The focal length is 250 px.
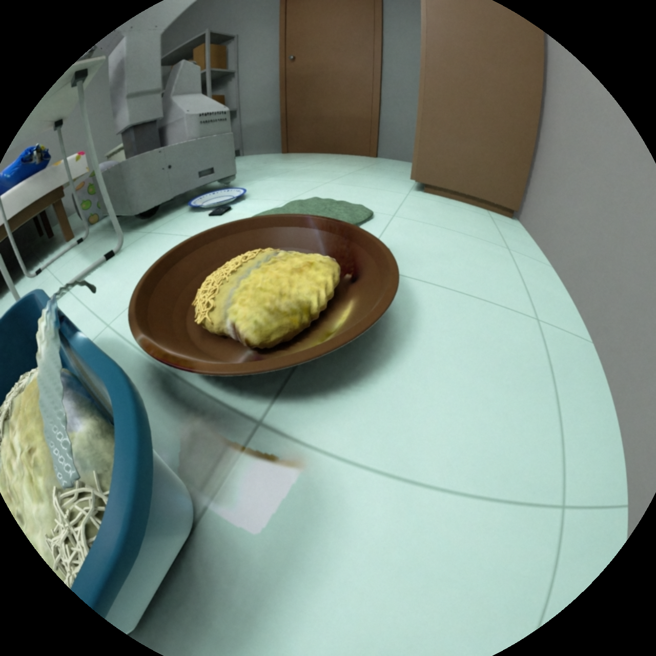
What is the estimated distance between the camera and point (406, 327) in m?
0.303

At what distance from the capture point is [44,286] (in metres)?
0.426

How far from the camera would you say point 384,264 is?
29.7cm

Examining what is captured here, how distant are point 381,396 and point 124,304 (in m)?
0.434

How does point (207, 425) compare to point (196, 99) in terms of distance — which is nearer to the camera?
point (207, 425)

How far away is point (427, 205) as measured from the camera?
2.327 ft

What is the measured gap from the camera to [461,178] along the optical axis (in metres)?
0.736

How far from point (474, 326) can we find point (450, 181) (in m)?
0.762

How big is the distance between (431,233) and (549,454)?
19.97 inches

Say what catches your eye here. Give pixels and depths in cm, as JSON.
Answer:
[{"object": "blue white dish", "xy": [211, 196], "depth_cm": 77.4}]

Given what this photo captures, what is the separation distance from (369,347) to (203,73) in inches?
112.01

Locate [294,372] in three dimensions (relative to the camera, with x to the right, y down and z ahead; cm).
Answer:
(-3.4, 4.5, 25.5)

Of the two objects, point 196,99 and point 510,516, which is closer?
point 510,516

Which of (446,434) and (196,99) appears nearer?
(446,434)

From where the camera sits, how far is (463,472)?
0.174 m

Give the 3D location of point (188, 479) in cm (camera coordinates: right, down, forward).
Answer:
(-11.9, 13.0, 16.7)

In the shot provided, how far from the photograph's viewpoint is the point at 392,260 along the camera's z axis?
288mm

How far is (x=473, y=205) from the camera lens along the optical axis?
79.8cm
